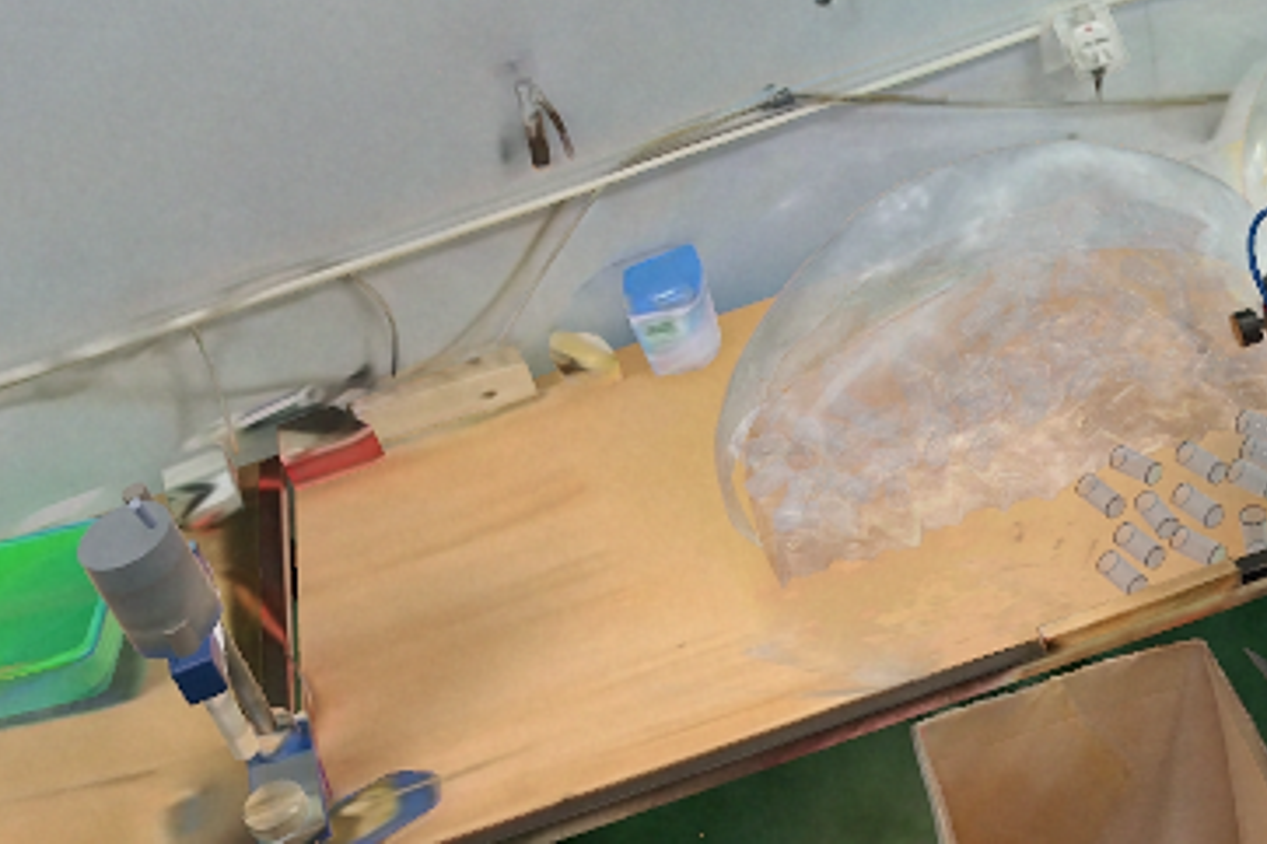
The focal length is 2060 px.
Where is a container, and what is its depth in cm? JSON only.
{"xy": [649, 302], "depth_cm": 267.4}
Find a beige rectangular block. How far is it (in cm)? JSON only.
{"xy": [425, 397], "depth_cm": 275.1}
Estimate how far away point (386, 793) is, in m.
2.24
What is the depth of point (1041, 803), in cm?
233.2
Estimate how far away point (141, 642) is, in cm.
202.5
